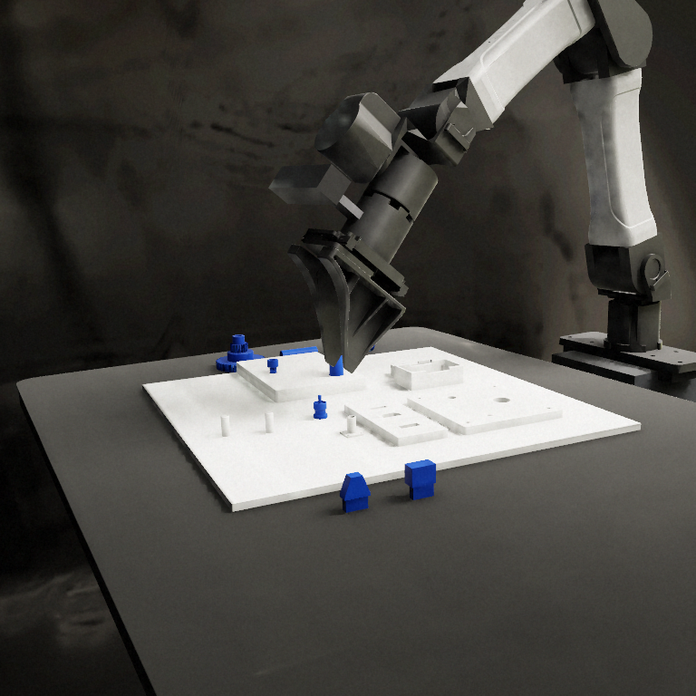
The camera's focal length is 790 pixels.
The photo places the small blue block @ [420, 484] at a depth of 58cm.
In this image, the depth of the spot at [644, 527] is roughly 52cm.
The z-distance from the camera to the spot at [528, 399] is 78cm.
Measured from the camera, the spot at [638, 543] is 50cm away.
The photo places the white task board @ [391, 409] at a depth of 76cm.
